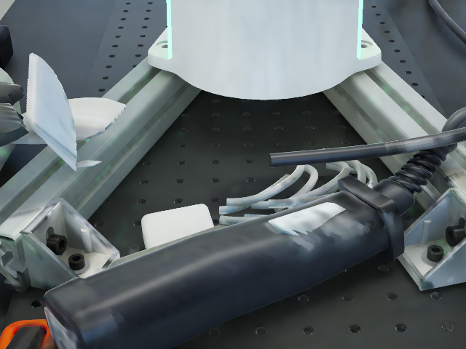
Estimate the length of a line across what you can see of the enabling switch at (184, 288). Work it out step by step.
Real size ≈ 21.7 cm
Opposite edges: (51, 337), (413, 205)
Size in pixels = √((413 − 51)² + (337 − 205)²) = 385 px
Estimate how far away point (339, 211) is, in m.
0.41
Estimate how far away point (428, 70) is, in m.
0.71
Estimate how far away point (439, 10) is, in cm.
80.8
